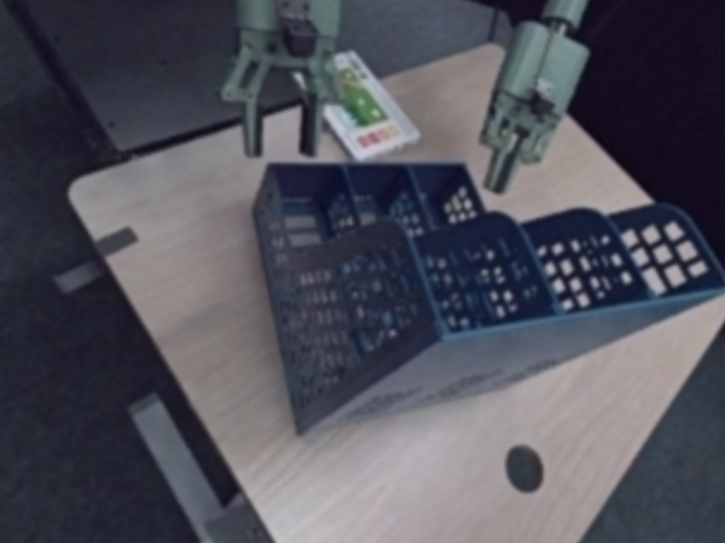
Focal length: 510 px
So how far away from us is the surface at (307, 503) in this picture? [mm] Just the number. 473
Quick one: the surface at (400, 44) or the surface at (647, 72), which is farther out from the camera? surface at (400, 44)
How far apart, point to point, are the surface at (647, 72) and the surface at (51, 63)? [mm] Just the number. 1710
I'd like the distance from the camera to the surface at (22, 116). [mm] Just the number. 1201
Which is the more faraway one, the surface at (465, 458) or the surface at (108, 340)? surface at (108, 340)
What's the distance from my viewpoint to the surface at (51, 63)? [mm] Just the number. 974
I'd like to know the distance between the surface at (465, 458) and the surface at (307, 503). [mm] Just the number. 173
